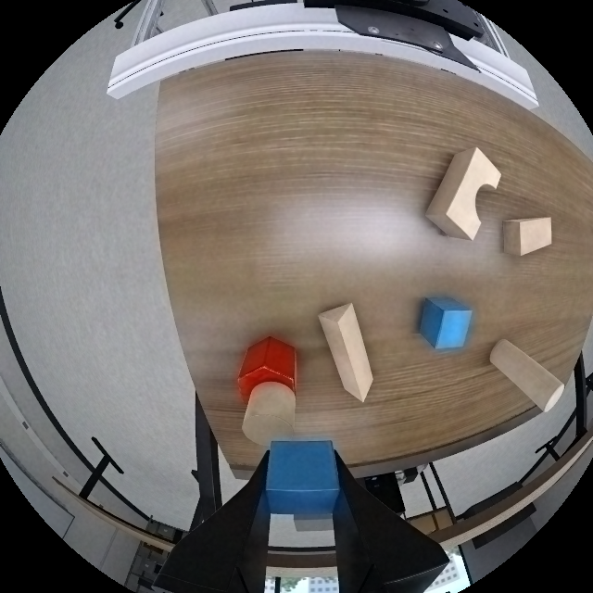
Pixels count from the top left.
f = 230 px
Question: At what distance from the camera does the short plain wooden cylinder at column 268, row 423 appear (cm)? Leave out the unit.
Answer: 11.3

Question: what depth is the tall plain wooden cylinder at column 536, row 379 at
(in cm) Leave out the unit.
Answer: 11.2

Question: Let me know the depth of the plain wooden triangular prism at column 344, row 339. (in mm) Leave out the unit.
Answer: 149

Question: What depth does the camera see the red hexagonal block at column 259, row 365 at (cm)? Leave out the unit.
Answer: 13.9

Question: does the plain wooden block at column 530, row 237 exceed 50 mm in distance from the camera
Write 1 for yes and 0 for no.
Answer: 1

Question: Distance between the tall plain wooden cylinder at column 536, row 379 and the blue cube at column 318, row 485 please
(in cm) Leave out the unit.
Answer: 19.9

